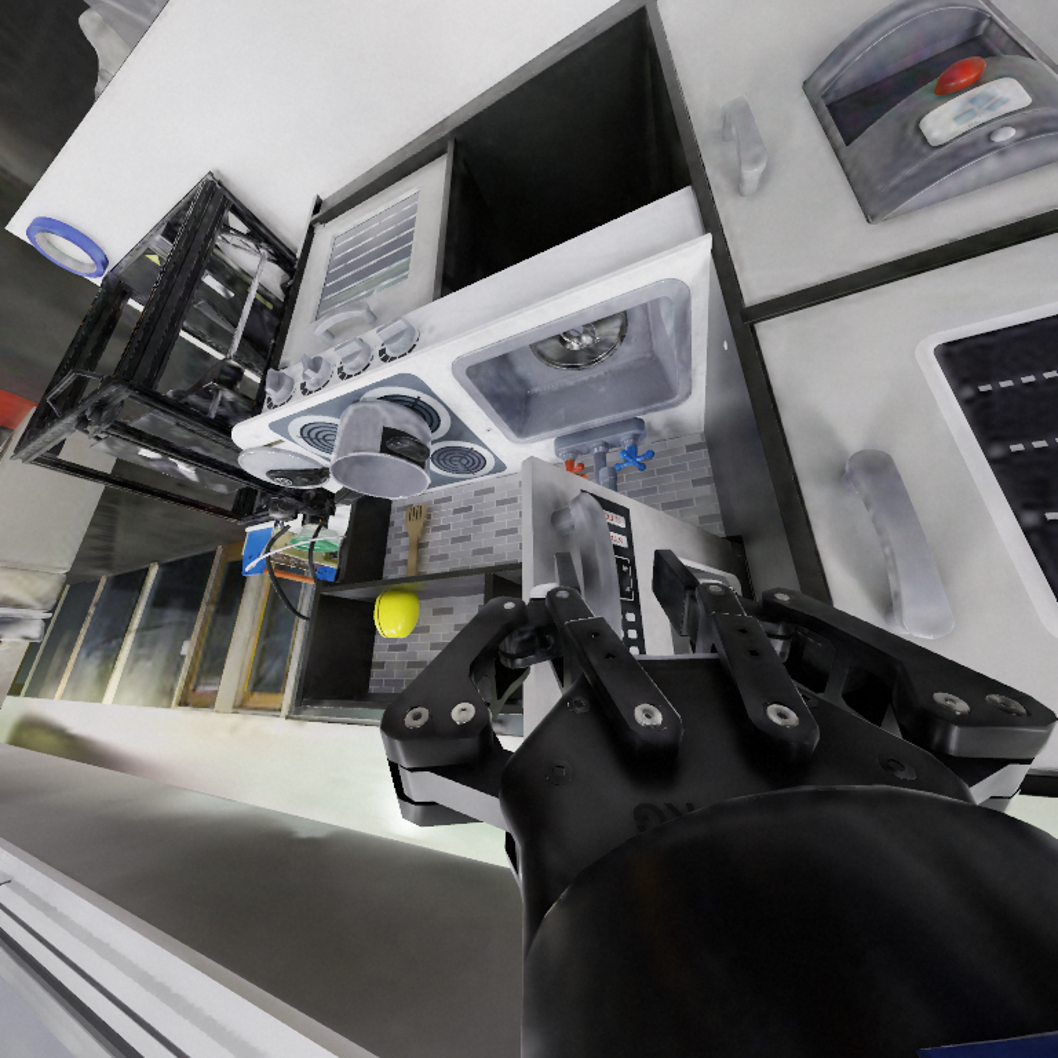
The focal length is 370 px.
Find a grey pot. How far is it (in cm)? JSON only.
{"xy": [372, 460], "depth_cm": 53.9}
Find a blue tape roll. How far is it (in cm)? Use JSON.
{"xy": [99, 269], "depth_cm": 78.9}
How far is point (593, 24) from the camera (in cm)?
50.2
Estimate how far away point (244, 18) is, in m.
0.50
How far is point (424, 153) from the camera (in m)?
0.58
